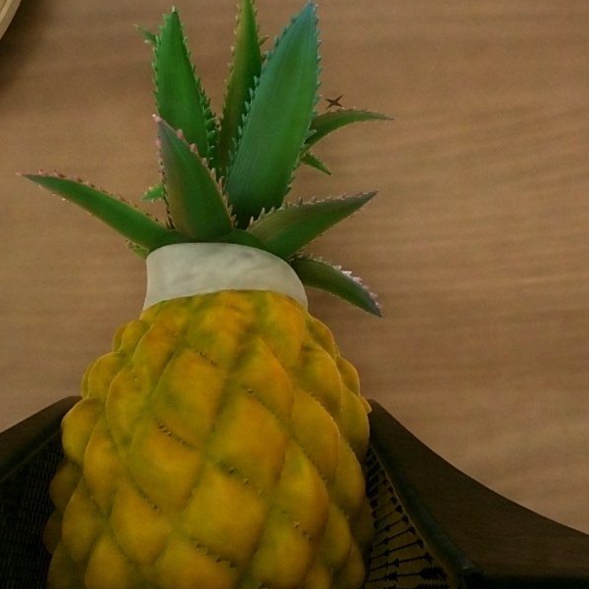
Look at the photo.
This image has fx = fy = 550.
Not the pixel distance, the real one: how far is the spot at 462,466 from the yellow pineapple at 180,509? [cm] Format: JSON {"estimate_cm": 10.6}
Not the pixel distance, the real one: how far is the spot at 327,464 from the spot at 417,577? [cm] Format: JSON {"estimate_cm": 2.3}
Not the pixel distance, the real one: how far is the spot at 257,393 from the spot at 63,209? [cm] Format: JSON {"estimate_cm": 11.8}
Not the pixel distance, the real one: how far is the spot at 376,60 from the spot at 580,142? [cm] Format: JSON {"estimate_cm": 7.1}
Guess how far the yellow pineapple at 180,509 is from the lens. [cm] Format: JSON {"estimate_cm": 7.6}
